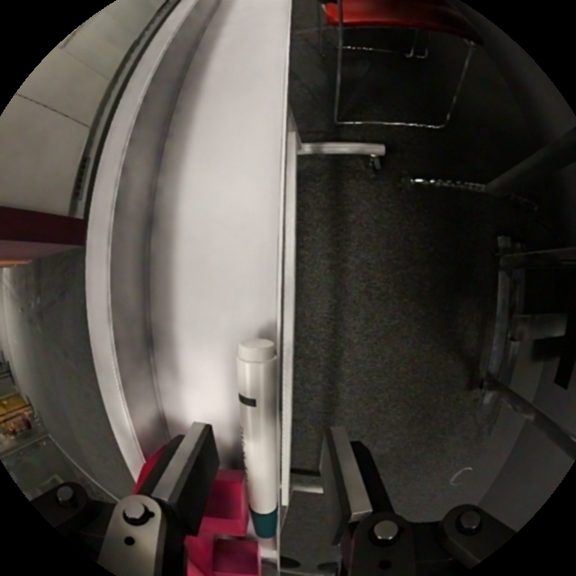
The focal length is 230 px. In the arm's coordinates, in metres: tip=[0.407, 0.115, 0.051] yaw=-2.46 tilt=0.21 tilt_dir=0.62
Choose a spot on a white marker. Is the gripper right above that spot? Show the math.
White marker: at (253, 357)
Where the gripper would land: (278, 426)
Gap right in the image ≈ -0.006 m
Gap up in the image ≈ 0.036 m
Image right, in the arm's axes = (cos(yaw), sin(yaw)) = (cos(-2.46), sin(-2.46)) = (-0.777, -0.630)
Image up, in the arm's axes = (-sin(yaw), cos(yaw)) = (0.630, -0.777)
Move = gap right · image right + gap up · image up = -0.006 · (-0.777, -0.630) + 0.036 · (0.630, -0.777) = (0.027, -0.024) m
Goal = tip + move = (0.407, 0.115) + (0.027, -0.024) = (0.434, 0.091) m
Distance to move = √(0.027² + (-0.024)²) = 0.036 m
Lined up (within 0.02 m)? 0.036 ≥ 0.02, so no
